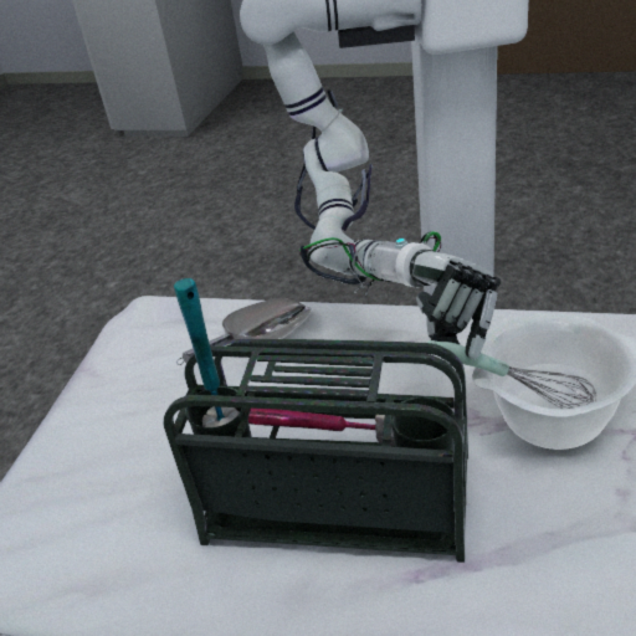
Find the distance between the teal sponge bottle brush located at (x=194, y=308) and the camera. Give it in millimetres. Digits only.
835
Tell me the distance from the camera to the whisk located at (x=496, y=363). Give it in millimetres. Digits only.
1014
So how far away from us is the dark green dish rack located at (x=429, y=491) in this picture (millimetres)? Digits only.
890
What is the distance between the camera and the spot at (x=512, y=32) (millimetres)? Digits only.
1206
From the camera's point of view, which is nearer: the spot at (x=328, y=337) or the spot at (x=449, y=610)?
spot at (x=449, y=610)
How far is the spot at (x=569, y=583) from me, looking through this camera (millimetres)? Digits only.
907
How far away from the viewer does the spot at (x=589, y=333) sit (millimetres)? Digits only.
1084
